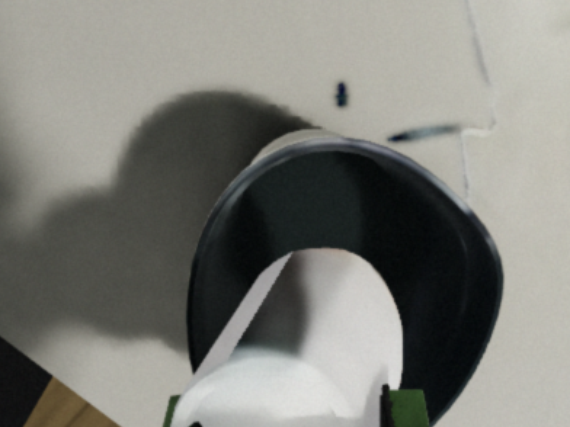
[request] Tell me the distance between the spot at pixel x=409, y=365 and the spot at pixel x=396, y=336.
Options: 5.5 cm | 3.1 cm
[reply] 5.5 cm
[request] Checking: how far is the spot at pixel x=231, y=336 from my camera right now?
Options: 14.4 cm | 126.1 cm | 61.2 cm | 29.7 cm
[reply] 14.4 cm
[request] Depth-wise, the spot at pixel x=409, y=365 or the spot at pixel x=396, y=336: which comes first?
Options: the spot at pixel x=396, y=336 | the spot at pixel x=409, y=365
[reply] the spot at pixel x=396, y=336
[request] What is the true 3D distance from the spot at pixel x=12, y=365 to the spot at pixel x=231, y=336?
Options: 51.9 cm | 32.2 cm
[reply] 51.9 cm
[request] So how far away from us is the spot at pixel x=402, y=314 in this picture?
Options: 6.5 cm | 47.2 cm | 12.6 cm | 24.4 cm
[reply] 24.4 cm
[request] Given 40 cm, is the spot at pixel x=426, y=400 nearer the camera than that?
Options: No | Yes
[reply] Yes
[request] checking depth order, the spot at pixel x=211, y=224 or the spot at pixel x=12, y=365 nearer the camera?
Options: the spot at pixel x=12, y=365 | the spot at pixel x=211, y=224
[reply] the spot at pixel x=211, y=224
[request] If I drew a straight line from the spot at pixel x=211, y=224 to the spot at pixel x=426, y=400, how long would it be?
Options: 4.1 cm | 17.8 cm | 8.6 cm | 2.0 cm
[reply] 8.6 cm
